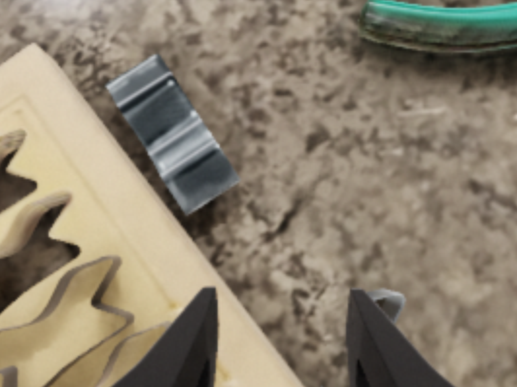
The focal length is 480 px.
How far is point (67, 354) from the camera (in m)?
0.158
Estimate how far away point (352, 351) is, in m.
0.102
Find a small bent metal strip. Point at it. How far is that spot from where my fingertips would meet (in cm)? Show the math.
Where the fingertips would meet: pixel (282, 309), depth ≈ 11.0 cm
Small bent metal strip: pixel (168, 146), depth ≈ 18.1 cm
Ahead = object depth − fingertip depth = 18.1 − 11.0 = 7.1 cm
Right of the fingertips ≈ -4.2 cm
Down from the fingertips ≈ -3.9 cm
Total distance = √(ahead² + right² + down²) = √(7.1² + (-4.2)² + (-3.9)²) = 9.1 cm
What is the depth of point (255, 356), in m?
0.158
